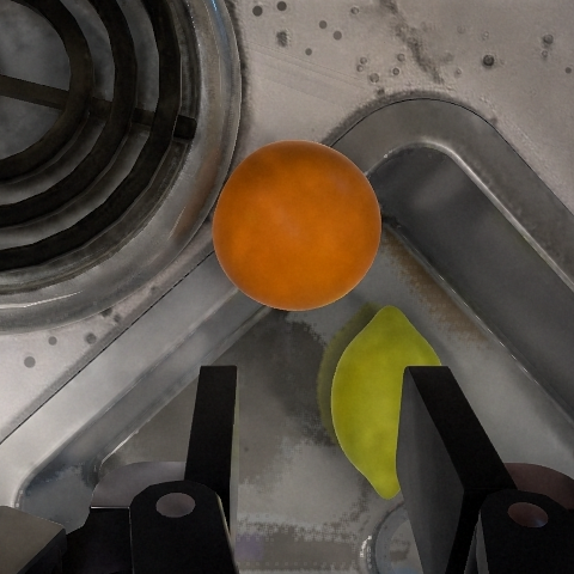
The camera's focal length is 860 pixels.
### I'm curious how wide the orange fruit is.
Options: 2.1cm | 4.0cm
4.0cm

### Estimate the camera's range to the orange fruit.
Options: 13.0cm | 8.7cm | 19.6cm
19.6cm

